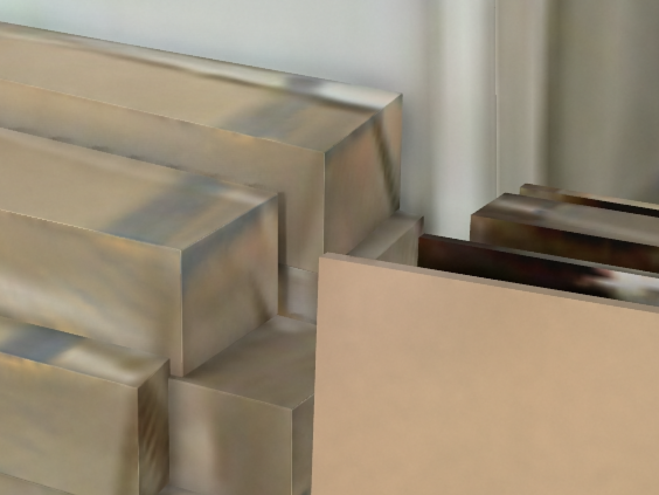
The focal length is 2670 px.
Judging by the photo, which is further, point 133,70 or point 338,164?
point 133,70

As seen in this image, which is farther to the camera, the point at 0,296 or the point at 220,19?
the point at 220,19

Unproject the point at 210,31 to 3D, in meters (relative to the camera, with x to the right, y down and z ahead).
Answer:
(-0.036, -0.065, 0.803)

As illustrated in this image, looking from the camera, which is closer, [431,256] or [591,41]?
[431,256]

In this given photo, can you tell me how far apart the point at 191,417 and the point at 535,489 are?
26.0 centimetres

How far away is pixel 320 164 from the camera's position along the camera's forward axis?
723 millimetres

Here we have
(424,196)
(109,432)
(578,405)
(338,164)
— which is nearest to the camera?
(578,405)

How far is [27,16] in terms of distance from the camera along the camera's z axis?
32.97 inches

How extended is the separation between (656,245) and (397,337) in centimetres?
5.0

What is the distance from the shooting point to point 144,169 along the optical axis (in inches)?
29.28

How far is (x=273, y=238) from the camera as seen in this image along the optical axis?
72.9 cm

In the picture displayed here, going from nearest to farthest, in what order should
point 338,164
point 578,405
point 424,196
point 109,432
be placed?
1. point 578,405
2. point 109,432
3. point 338,164
4. point 424,196

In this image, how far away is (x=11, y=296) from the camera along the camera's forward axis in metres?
0.718

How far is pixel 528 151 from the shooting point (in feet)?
2.530

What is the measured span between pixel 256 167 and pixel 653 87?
132 millimetres

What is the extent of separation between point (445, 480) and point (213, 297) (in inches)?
10.11

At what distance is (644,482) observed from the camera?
438mm

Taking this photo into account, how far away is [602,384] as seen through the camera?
43.7cm

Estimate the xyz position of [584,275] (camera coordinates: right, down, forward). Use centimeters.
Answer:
(4.3, 0.5, 45.2)

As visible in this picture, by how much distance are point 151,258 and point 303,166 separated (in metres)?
0.059

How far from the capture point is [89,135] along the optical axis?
2.526ft

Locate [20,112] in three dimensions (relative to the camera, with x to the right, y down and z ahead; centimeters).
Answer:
(-9.1, -3.9, 78.4)

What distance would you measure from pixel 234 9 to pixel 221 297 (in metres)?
0.122
